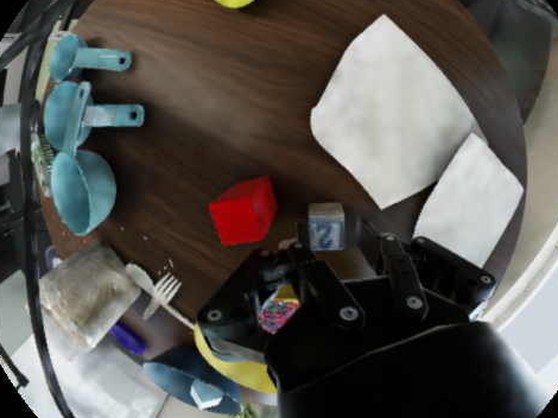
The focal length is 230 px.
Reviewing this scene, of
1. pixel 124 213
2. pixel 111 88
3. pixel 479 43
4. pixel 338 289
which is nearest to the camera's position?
pixel 338 289

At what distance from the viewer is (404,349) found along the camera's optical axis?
0.03 meters

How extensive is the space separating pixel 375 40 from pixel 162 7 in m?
0.20

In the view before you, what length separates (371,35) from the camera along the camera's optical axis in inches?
5.02

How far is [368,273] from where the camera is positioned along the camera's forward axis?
20.4 cm

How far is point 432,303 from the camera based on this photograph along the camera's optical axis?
7.1 cm

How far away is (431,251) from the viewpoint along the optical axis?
0.10m

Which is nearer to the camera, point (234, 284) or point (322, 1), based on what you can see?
point (234, 284)

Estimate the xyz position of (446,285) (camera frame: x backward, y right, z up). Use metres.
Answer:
(-0.099, 0.095, -0.045)

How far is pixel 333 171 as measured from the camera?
0.575 ft

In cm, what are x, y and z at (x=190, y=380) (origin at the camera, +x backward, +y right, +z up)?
(-32.5, -17.2, -32.8)

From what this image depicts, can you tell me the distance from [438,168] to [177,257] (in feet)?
0.90

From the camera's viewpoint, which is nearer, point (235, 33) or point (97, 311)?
point (235, 33)

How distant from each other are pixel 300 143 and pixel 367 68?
0.265ft

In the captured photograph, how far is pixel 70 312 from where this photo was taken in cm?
15.6

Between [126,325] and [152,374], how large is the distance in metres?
0.10

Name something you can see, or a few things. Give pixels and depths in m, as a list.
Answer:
- napkin (400,128): 0.152 m
- large teal scoop (76,173): 0.199 m
- wooden number cube (324,235): 0.165 m
- red block (243,217): 0.137 m

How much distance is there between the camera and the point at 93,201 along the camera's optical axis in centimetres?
16.5
